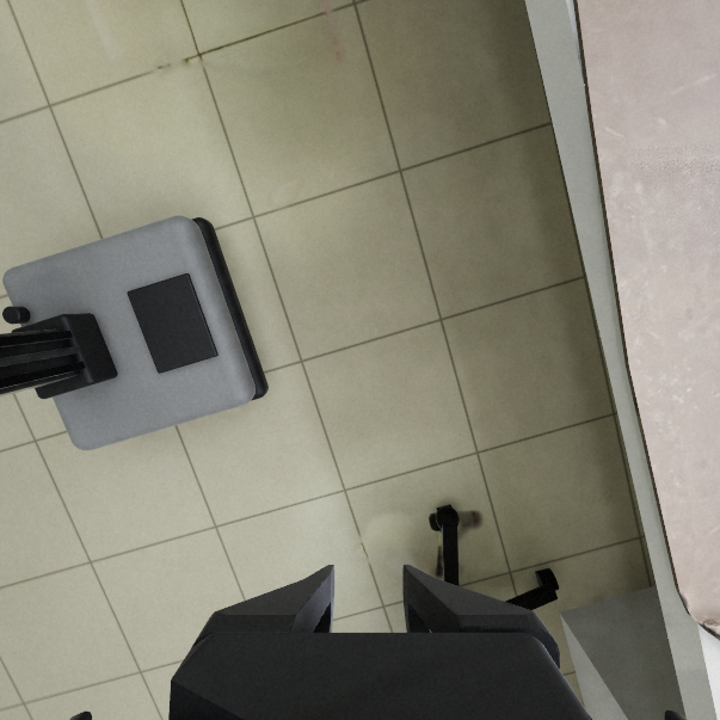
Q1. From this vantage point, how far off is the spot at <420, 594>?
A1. Its depth is about 10.8 cm.

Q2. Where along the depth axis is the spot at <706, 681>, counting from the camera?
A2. Close to 25.3 cm.

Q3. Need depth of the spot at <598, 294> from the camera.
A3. It's 23.1 cm away.

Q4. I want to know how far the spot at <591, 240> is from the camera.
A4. About 22.1 cm from the camera.

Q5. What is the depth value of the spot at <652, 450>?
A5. Close to 21.7 cm.

